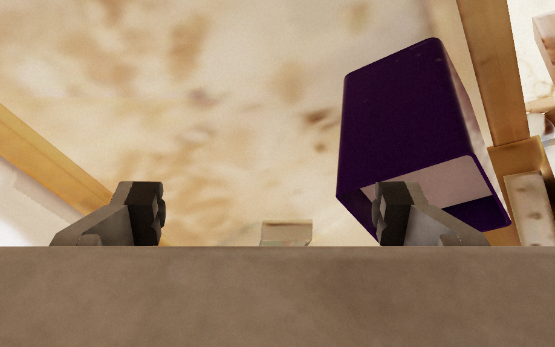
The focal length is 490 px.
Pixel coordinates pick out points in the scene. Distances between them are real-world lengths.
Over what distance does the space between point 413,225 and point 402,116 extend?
4.72 inches

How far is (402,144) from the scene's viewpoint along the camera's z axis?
0.259 metres

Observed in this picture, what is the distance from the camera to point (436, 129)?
0.252 m

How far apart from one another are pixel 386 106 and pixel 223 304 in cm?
19.9

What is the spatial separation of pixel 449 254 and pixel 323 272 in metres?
0.034

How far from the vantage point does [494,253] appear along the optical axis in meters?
0.129

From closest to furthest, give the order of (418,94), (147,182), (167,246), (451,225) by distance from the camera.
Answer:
(167,246), (451,225), (147,182), (418,94)

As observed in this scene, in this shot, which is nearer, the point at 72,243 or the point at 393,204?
the point at 72,243

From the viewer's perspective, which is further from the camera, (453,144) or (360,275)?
(453,144)

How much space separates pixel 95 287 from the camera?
0.380 ft

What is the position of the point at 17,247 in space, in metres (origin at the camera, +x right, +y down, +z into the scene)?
(-0.069, 0.020, 0.129)

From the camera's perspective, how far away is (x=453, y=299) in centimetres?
11.5

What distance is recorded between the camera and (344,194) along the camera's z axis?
0.901 feet

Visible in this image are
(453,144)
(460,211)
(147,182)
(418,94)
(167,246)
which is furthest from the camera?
(460,211)

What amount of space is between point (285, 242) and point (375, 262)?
384 millimetres

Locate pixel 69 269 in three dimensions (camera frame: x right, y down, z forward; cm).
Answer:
(-5.2, 2.4, 12.1)

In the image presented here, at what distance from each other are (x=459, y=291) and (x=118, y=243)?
0.106m

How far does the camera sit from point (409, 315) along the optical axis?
0.111 meters

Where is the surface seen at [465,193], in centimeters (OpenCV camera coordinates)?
(11.1, 1.2, 29.3)

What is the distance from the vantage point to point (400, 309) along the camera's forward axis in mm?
112

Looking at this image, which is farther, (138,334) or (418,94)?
(418,94)

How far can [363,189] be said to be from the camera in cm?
29.6

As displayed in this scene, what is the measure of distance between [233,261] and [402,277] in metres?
0.042
